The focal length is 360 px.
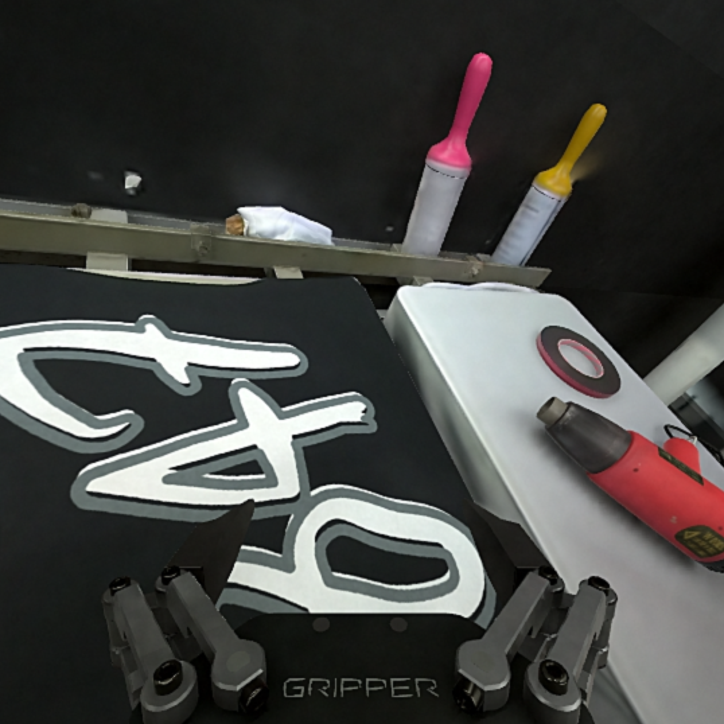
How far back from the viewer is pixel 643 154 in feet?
2.50

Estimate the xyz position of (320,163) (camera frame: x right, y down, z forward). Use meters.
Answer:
(-0.062, -0.286, 0.550)

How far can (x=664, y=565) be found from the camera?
0.38 m

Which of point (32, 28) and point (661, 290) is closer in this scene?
point (32, 28)

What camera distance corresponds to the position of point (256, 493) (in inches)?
11.13

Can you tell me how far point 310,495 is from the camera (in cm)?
29.6

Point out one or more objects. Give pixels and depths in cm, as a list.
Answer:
- rail (166, 248): 44.9 cm
- lint roller (529, 217): 68.9 cm
- red heat gun (599, 448): 38.4 cm

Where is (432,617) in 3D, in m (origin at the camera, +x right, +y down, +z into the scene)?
(0.018, 0.068, 0.093)

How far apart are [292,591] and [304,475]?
0.09m

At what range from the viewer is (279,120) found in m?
0.49

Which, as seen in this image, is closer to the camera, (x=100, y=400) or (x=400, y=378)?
(x=100, y=400)

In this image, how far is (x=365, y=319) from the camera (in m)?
0.48

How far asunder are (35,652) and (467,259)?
692mm

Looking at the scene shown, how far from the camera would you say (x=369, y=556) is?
280 mm

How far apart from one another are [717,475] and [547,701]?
65.8 centimetres

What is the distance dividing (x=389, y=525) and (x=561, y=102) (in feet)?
2.29

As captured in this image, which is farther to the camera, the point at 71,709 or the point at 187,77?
the point at 187,77

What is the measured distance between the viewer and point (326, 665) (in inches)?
3.12
